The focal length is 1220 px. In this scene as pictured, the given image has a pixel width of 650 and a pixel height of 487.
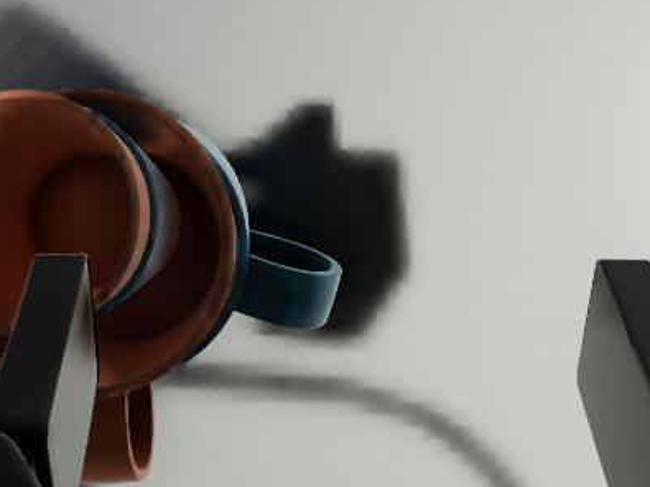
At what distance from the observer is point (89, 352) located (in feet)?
0.537

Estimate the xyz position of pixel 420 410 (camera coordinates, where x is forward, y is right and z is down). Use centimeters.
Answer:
(29.6, 2.3, 4.0)

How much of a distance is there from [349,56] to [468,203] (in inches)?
1.72

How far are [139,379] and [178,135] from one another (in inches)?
1.81

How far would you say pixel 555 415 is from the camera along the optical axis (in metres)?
0.293

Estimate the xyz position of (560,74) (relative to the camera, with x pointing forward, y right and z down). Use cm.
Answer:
(27.8, 5.3, -3.8)

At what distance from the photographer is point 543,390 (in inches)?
11.52

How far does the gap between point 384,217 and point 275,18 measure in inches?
2.08

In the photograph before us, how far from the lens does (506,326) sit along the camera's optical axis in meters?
0.290

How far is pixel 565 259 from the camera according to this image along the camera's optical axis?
0.286 metres

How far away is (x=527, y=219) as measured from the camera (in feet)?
0.935

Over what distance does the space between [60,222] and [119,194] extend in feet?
0.045

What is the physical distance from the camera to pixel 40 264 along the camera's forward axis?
0.516ft

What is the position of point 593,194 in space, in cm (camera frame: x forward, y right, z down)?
(28.3, 6.1, -1.1)

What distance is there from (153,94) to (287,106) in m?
0.032

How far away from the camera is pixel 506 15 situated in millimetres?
276

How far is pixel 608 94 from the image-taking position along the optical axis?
10.94 inches
